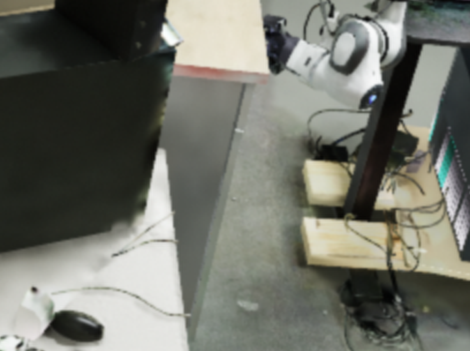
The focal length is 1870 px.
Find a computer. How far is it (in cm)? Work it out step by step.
Pixel: (82, 140)
Edge pixels: (12, 14), (44, 244)
Apparent size = √((44 − 12)² + (244 − 14)²) = 232 px
Physical size ≈ 45.1 cm
Distance from the camera = focal length × physical size / apparent size = 1870 × 45.1 / 232 = 363.5 cm
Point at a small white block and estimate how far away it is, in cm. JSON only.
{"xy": [34, 318], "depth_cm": 324.0}
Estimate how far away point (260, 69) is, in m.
3.787
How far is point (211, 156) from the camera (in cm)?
393.4
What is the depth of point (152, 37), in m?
3.316
